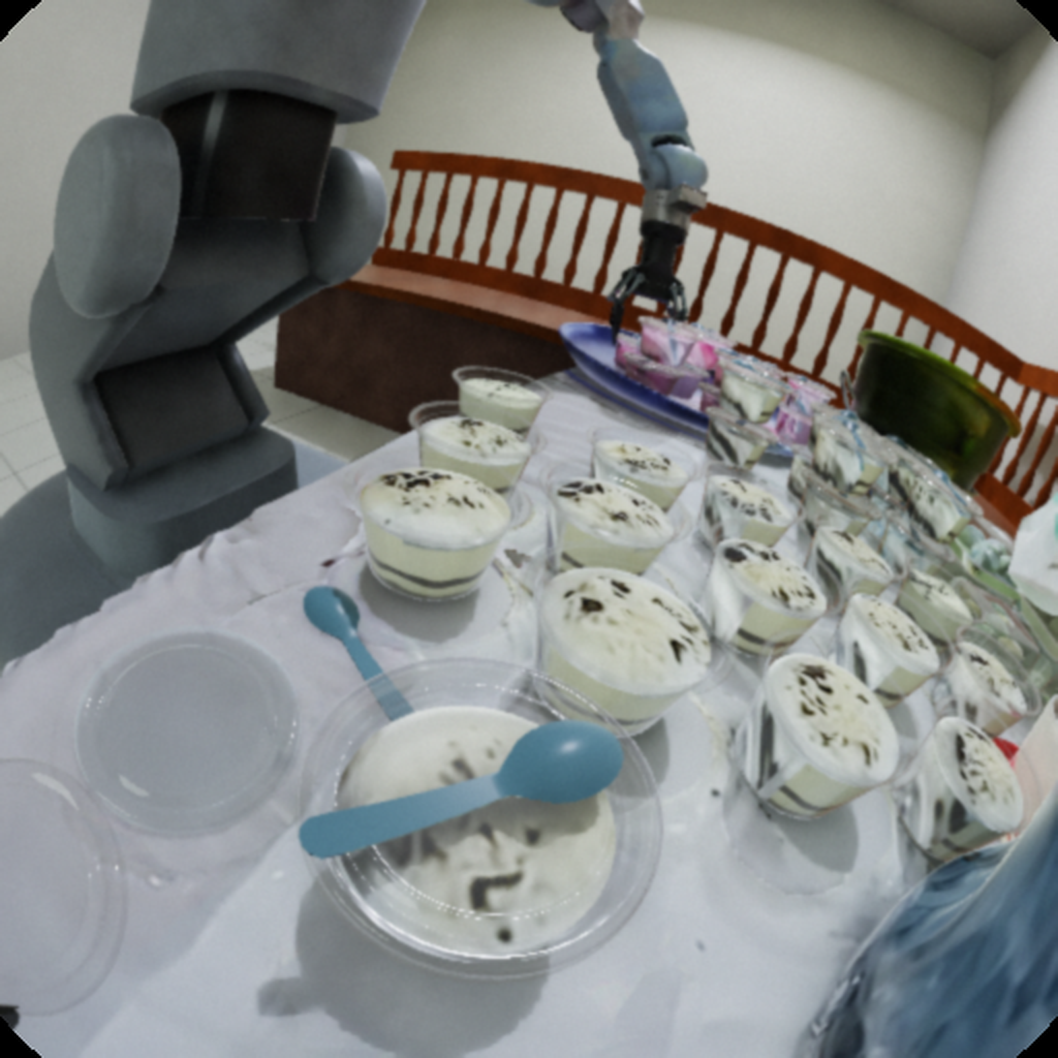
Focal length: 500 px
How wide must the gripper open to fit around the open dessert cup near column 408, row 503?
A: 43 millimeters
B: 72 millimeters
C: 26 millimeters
B
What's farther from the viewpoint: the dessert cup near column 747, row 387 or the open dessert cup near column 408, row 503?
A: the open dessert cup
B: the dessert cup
B
